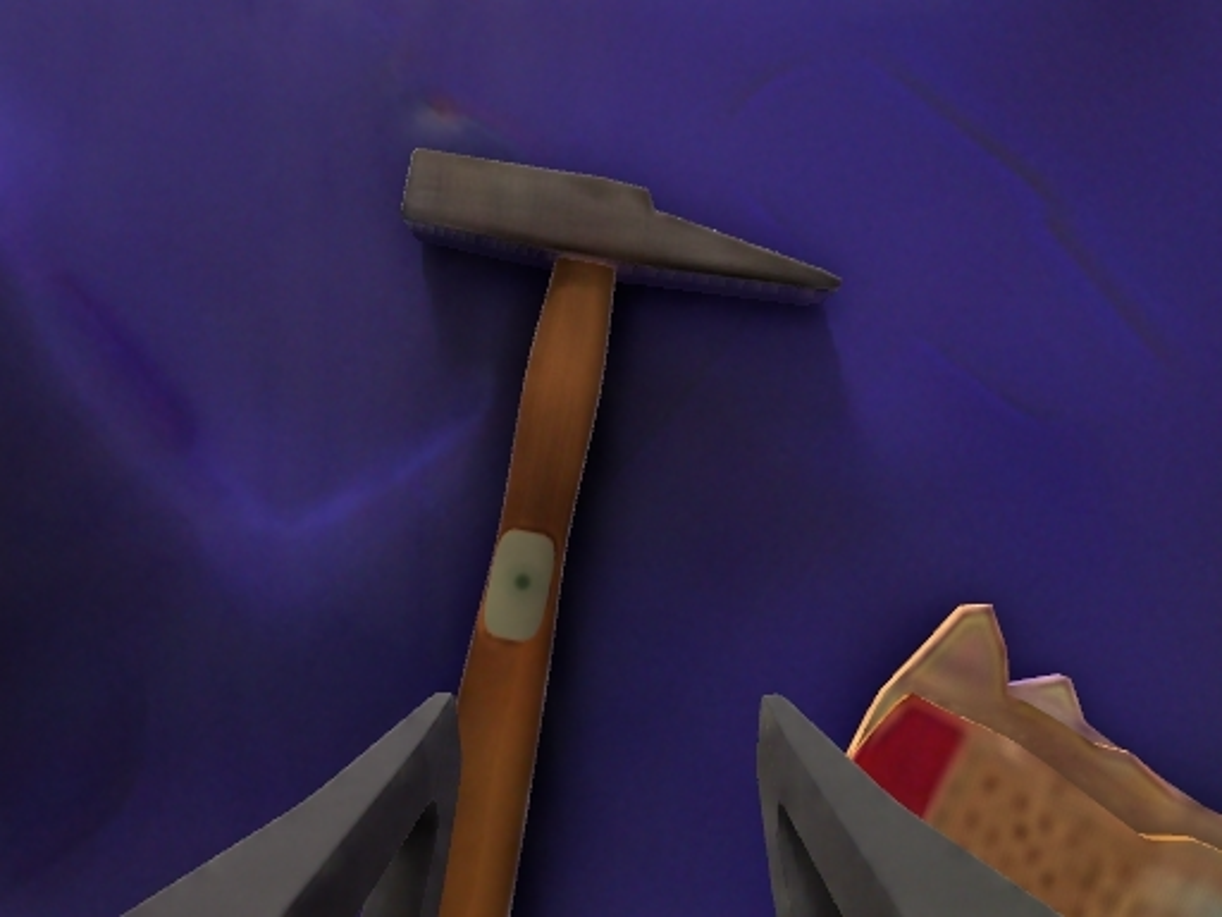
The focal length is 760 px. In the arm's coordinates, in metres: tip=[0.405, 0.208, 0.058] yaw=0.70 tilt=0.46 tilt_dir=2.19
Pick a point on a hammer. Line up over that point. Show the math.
Hammer: pixel (457, 189)
Spot straight below the gripper: (602, 617)
Offset right in the picture: about -0.039 m
Offset up in the picture: about 0.117 m
Picture right, in the arm's axes = (cos(yaw), sin(yaw)) = (cos(0.70), sin(0.70)) = (0.765, 0.644)
Picture up, in the arm's axes = (-sin(yaw), cos(yaw)) = (-0.644, 0.765)
Move = offset right * picture right + offset up * picture up = -0.039 * (0.765, 0.644) + 0.117 * (-0.644, 0.765) = (-0.105, 0.064) m
Target = tip + move = (0.405, 0.208) + (-0.105, 0.064) = (0.300, 0.272) m
Length of the move = sqrt((-0.105)^2 + 0.064^2) = 0.123 m
Lined up already (within 0.02 m)? 0.123 >= 0.02, so no
